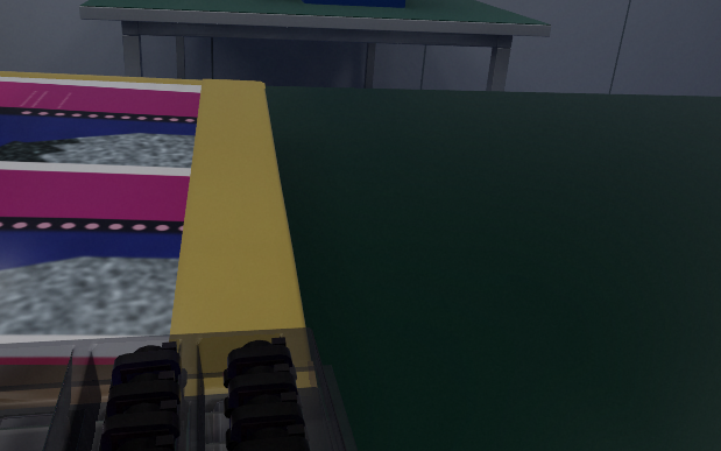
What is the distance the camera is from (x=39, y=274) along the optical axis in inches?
12.54

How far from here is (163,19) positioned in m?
1.571

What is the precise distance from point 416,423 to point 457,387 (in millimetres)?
36

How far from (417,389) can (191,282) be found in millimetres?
123

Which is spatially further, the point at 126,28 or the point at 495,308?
the point at 126,28

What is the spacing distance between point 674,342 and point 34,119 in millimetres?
475

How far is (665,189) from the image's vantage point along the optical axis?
61.6 cm

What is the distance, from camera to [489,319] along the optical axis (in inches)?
15.20

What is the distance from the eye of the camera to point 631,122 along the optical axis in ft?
2.744

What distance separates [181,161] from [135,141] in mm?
51

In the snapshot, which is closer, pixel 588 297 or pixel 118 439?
pixel 118 439

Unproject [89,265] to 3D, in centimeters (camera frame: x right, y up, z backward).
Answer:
(-13.8, -2.0, -33.0)

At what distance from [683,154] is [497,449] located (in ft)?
1.802

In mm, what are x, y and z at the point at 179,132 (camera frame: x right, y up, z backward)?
(-143, 74, -513)

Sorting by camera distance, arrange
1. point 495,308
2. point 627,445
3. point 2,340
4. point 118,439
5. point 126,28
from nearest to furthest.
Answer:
point 118,439
point 2,340
point 627,445
point 495,308
point 126,28

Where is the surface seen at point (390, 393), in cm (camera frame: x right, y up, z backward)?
(1.4, -8.0, -31.9)

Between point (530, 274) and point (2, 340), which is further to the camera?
point (530, 274)

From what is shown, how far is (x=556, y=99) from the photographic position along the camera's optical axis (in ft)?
3.051

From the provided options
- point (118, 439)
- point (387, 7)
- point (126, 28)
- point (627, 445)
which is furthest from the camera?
point (387, 7)

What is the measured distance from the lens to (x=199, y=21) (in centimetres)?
158.8

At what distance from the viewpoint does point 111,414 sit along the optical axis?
0.192 metres

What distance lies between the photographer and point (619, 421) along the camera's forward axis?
31.4cm

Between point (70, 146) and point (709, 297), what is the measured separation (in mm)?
447
